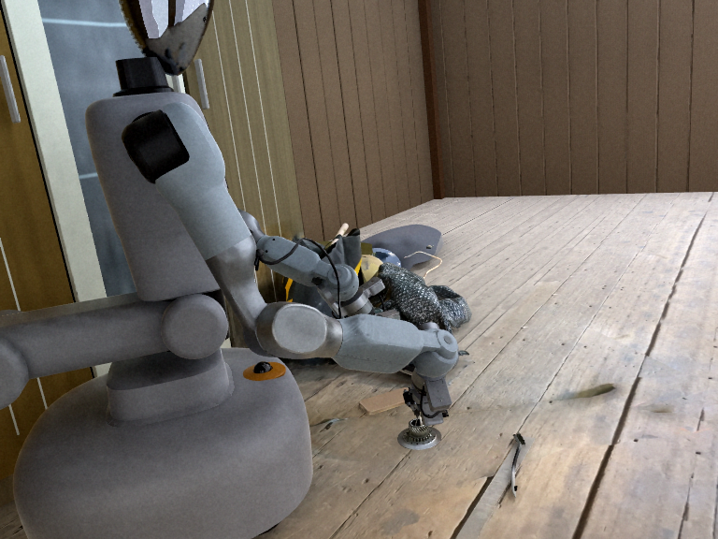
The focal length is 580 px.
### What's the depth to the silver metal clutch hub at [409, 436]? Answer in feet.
4.6 feet, roughly.

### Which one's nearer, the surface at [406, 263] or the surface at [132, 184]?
That would be the surface at [132, 184].

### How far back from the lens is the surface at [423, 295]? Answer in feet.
Estimated at 6.1 feet.

